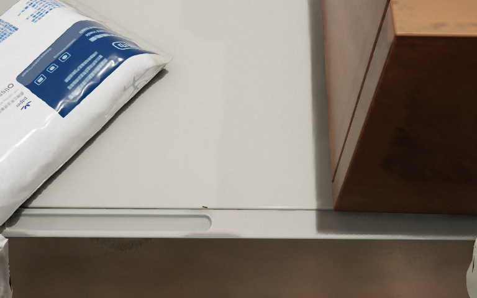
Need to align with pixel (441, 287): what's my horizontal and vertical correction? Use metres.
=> 0.150 to the right and 0.152 down
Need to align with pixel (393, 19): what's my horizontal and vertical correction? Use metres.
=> 0.050 to the right and 0.041 up
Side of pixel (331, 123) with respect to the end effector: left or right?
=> right
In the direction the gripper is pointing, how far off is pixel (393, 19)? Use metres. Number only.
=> 0.086
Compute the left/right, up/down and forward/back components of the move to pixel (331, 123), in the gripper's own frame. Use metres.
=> 0.055 to the right, 0.019 down and 0.209 forward
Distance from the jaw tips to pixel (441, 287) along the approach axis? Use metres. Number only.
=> 0.253
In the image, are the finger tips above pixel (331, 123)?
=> no
